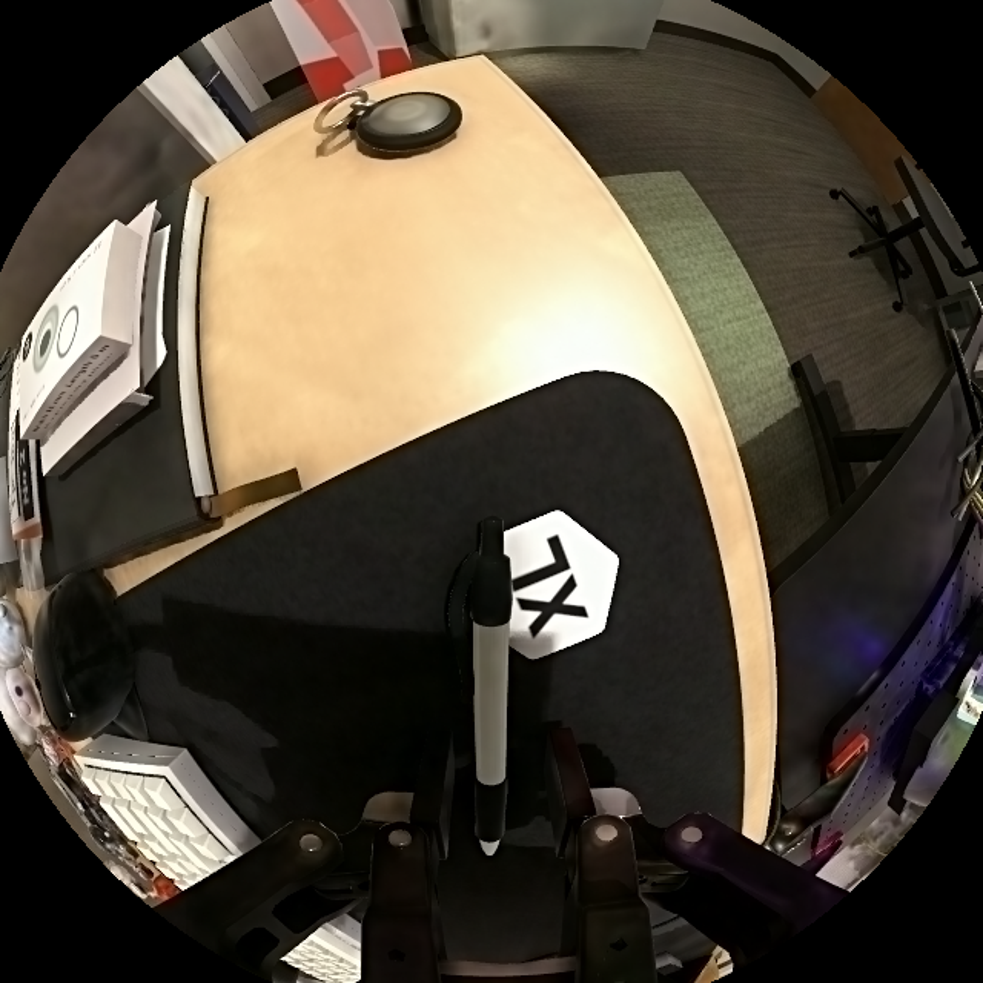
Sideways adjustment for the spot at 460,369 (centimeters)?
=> Left 1.1 cm
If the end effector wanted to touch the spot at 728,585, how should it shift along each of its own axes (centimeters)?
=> Right 7.8 cm; up 5.0 cm; forward 1.0 cm
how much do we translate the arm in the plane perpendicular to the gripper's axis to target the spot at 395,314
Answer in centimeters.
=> Left 3.1 cm; up 13.5 cm
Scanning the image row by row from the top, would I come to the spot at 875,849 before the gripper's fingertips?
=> No
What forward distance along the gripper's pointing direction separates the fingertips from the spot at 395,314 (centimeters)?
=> 1.0 cm
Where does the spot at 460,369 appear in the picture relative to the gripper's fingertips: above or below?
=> Above
